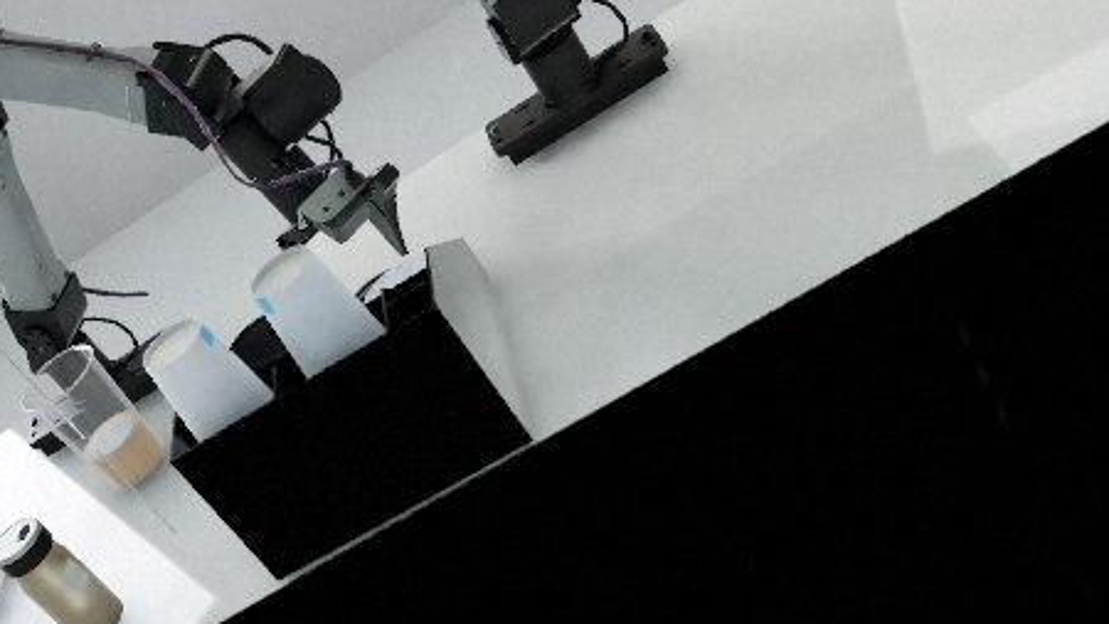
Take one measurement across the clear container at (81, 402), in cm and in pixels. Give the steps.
True size ≈ 15.7 cm
Edge pixels: (44, 365), (152, 473)
Size in pixels = √((152 − 44)² + (473 − 365)²) = 153 px
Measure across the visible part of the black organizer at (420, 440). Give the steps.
True size ≈ 29.5 cm
Edge pixels: (219, 516), (502, 328)
Size in pixels = √((502 − 219)² + (516 − 328)²) = 340 px
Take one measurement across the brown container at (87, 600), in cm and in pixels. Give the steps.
True size ≈ 5.4 cm
Edge pixels: (51, 617), (93, 573)
Size in pixels = √((93 − 51)² + (617 − 573)²) = 61 px
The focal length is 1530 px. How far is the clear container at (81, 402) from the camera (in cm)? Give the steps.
Depth = focal length × true size ÷ size in pixels = 1530 × 15.7 ÷ 153 = 157.0 cm
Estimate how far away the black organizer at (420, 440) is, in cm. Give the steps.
Depth = focal length × true size ÷ size in pixels = 1530 × 29.5 ÷ 340 = 132.8 cm
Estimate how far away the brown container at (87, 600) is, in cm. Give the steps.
Depth = focal length × true size ÷ size in pixels = 1530 × 5.4 ÷ 61 = 135.4 cm
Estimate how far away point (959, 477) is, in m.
1.28
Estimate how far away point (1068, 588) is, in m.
1.37
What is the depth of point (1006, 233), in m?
1.15
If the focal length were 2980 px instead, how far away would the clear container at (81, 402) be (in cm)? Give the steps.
Depth = focal length × true size ÷ size in pixels = 2980 × 15.7 ÷ 153 = 305.8 cm
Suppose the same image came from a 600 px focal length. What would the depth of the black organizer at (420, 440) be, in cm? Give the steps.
Depth = focal length × true size ÷ size in pixels = 600 × 29.5 ÷ 340 = 52.1 cm
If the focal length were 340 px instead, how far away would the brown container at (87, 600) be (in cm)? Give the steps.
Depth = focal length × true size ÷ size in pixels = 340 × 5.4 ÷ 61 = 30.1 cm
